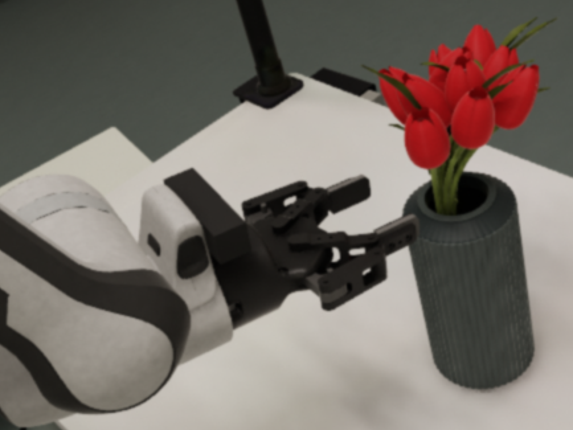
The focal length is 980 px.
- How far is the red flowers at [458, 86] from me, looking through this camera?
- The picture puts the red flowers at [458, 86] at a depth of 74.5cm.
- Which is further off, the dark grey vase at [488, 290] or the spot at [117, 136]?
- Measured from the camera, the farther of the dark grey vase at [488, 290] and the spot at [117, 136] is the spot at [117, 136].
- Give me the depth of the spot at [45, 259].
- Seen from the camera, the spot at [45, 259] lies at a depth of 52.6cm.
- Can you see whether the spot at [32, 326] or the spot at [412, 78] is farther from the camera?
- Depth comparison of the spot at [32, 326] and the spot at [412, 78]: the farther is the spot at [412, 78].
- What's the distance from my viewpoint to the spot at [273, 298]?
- The camera sees the spot at [273, 298] at a depth of 73.7cm.
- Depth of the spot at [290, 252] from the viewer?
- Seen from the camera, the spot at [290, 252] lies at a depth of 75.5cm.
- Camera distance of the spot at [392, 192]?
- The depth of the spot at [392, 192] is 117.2cm.
